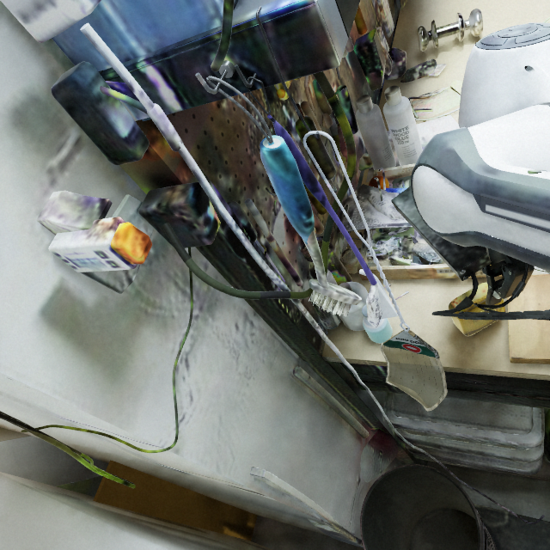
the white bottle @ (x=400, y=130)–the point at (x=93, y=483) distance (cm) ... 118.8
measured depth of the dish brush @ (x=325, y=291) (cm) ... 52.3
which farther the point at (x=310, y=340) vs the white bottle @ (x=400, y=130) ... white bottle @ (x=400, y=130)
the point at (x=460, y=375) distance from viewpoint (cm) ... 77.5
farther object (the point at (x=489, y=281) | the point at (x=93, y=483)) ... point at (x=93, y=483)
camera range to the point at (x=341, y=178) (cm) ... 95.1
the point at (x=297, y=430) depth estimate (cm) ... 84.9
